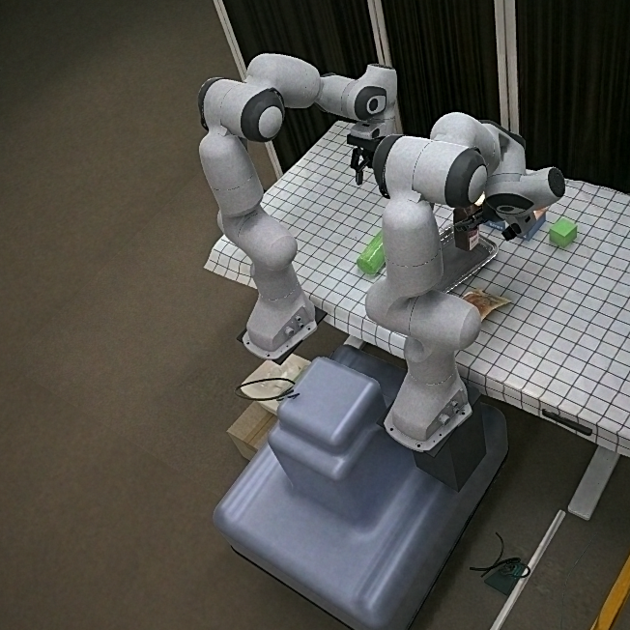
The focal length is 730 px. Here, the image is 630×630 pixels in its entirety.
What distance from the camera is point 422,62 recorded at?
2.64m

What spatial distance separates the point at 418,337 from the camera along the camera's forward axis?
150.4 centimetres

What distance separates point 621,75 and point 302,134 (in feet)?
3.90

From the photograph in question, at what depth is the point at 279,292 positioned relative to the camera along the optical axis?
189.7 cm

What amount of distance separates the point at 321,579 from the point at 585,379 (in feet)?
2.82

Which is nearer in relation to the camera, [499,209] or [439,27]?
[499,209]

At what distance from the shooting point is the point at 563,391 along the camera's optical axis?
1710 mm

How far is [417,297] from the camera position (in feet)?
4.89

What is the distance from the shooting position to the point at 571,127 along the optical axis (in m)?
2.56

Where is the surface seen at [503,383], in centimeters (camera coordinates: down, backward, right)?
(16.6, -176.4, 45.9)

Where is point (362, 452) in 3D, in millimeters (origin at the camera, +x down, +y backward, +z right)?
(343, -1822, 120)

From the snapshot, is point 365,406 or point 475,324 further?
point 365,406

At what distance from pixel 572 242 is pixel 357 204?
66.5 centimetres

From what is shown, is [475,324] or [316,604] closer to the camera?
[475,324]

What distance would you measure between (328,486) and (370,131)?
917 mm

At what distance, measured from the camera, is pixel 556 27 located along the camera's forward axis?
89.34 inches

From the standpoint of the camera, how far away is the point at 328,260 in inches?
85.07
